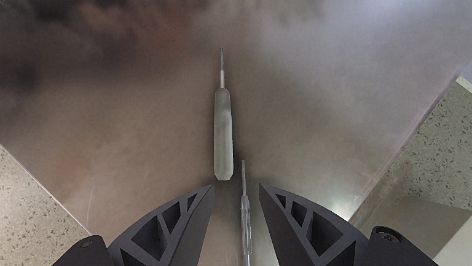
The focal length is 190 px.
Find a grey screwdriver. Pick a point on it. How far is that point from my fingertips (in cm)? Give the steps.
Where the fingertips would meet: pixel (236, 201), depth: about 11.6 cm
Grey screwdriver: pixel (220, 123), depth: about 13.1 cm
Forward = object depth - fingertip depth = 13.1 - 11.6 = 1.5 cm
Right of the fingertips: about -1.1 cm
Down from the fingertips: about -4.9 cm
Total distance = sqrt(forward^2 + right^2 + down^2) = sqrt(1.5^2 + (-1.1)^2 + (-4.9)^2) = 5.2 cm
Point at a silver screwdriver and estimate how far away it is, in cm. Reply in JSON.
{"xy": [246, 235], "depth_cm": 12.7}
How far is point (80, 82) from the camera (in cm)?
14.7
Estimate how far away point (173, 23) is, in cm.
15.4
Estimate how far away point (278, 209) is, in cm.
7.7
